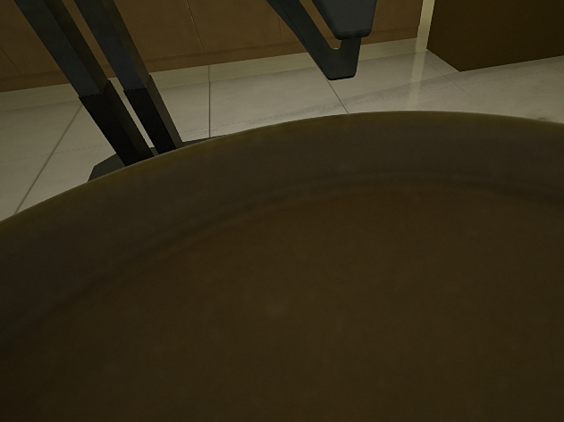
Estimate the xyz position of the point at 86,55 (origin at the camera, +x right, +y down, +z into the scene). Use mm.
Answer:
(-411, -343, 766)

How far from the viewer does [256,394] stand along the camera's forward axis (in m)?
0.081

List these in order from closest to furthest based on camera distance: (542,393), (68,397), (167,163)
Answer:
(542,393), (68,397), (167,163)

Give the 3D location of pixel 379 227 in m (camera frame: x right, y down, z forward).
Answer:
(0.039, 0.006, 0.111)

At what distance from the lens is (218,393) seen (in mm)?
83

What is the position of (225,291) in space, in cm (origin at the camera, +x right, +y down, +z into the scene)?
(-1.6, 2.7, 10.5)

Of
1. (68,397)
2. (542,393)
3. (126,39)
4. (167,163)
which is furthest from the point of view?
(126,39)

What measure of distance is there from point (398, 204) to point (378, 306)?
46mm

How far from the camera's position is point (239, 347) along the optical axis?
0.091 m

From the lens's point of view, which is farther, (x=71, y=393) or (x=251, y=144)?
(x=251, y=144)

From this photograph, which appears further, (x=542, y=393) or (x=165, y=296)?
(x=165, y=296)

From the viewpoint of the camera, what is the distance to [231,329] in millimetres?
95

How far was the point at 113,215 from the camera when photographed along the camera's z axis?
0.120m

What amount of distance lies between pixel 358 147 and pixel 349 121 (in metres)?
0.012

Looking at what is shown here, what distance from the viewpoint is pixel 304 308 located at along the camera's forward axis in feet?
0.310

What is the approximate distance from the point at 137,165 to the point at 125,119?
0.848 m

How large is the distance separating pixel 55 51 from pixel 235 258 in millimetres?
821

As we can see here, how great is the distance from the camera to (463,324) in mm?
80

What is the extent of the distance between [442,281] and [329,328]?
0.041 m

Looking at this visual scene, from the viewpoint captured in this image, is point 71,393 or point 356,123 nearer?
point 71,393

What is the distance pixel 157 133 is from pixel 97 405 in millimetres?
860

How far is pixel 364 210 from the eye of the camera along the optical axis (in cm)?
11.8

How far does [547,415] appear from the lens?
0.061 meters
